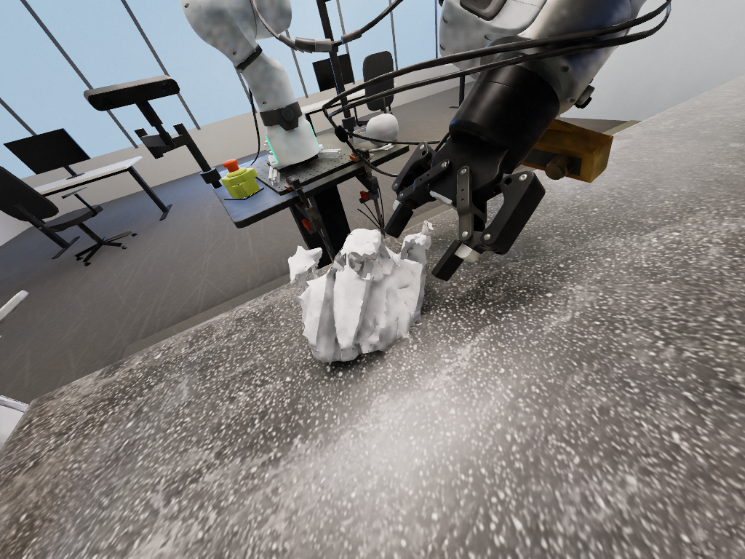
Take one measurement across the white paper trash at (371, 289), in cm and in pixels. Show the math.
Real size ≈ 11.5 cm
Edges: (302, 309), (426, 274)
Size in pixels = sqrt((426 - 302)^2 + (309 - 274)^2) = 129 px
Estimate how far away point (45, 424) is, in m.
0.23
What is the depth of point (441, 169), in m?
0.23
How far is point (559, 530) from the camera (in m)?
0.12
